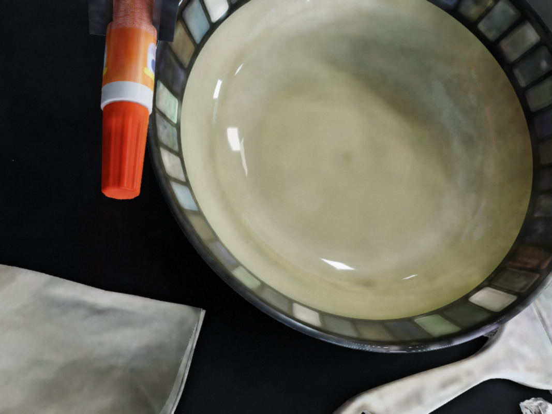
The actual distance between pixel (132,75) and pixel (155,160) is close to 7.5cm.
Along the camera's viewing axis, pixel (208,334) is 36.8cm out.
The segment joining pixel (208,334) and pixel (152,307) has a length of 2.9cm.
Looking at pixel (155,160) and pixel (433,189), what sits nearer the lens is pixel (155,160).
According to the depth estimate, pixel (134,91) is 24.9cm from the camera.
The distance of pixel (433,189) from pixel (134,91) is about 19.5cm.
